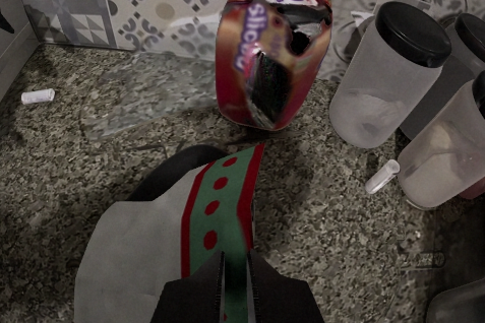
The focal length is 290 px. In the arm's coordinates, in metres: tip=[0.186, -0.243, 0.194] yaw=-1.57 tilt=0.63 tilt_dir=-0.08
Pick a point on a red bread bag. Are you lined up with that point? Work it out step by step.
Red bread bag: pixel (255, 37)
Spot straight below the gripper: (223, 275)
Error right in the picture ≈ 0.023 m
Error up in the picture ≈ 0.185 m
Picture right, in the arm's axes = (cos(yaw), sin(yaw)) = (cos(-1.57), sin(-1.57)) = (0.001, -1.000)
Picture up, in the arm's axes = (-sin(yaw), cos(yaw)) = (1.000, 0.001)
Move = error right × picture right + error up × picture up = 0.023 × (0.001, -1.000) + 0.185 × (1.000, 0.001) = (0.185, -0.023) m
Target = tip + move = (0.186, -0.243) + (0.185, -0.023) = (0.371, -0.266) m
Length of the move = √(0.185² + (-0.023)²) = 0.186 m
Lined up (within 0.02 m)? 0.186 ≥ 0.02, so no
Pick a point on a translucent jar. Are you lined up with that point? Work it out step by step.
Translucent jar: pixel (375, 115)
Spot straight below the gripper: (223, 275)
Error right in the picture ≈ 0.168 m
Error up in the picture ≈ 0.159 m
Picture right, in the arm's axes = (cos(yaw), sin(yaw)) = (cos(-1.57), sin(-1.57)) = (0.001, -1.000)
Picture up, in the arm's axes = (-sin(yaw), cos(yaw)) = (1.000, 0.001)
Move = error right × picture right + error up × picture up = 0.168 × (0.001, -1.000) + 0.159 × (1.000, 0.001) = (0.159, -0.168) m
Target = tip + move = (0.186, -0.243) + (0.159, -0.168) = (0.345, -0.411) m
Length of the move = √(0.159² + (-0.168)²) = 0.231 m
Lined up (within 0.02 m)? 0.231 ≥ 0.02, so no
